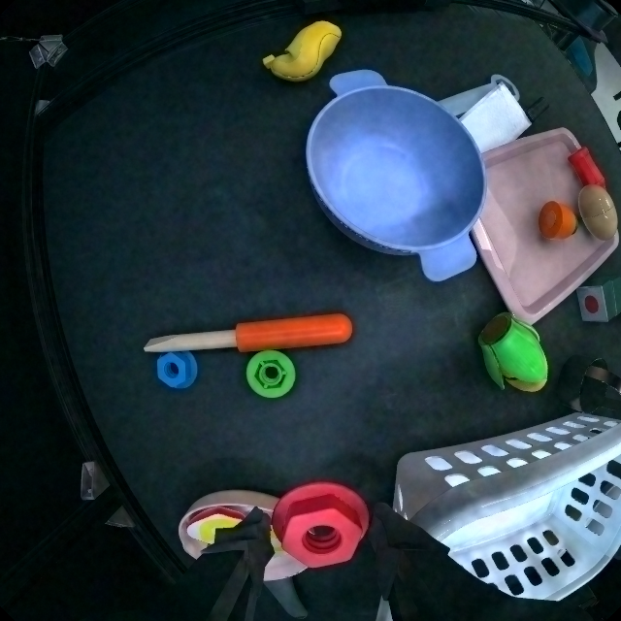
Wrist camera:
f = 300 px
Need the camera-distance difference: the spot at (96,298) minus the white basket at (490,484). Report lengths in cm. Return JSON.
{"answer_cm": 10.2}
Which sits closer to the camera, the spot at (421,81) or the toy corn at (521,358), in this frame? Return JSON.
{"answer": "toy corn at (521,358)"}
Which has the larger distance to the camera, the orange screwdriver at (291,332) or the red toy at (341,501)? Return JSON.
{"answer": "orange screwdriver"}
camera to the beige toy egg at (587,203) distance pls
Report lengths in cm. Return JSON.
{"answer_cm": 18.5}
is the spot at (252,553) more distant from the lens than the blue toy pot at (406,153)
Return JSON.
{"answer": false}
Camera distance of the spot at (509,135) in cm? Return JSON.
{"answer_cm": 20.4}
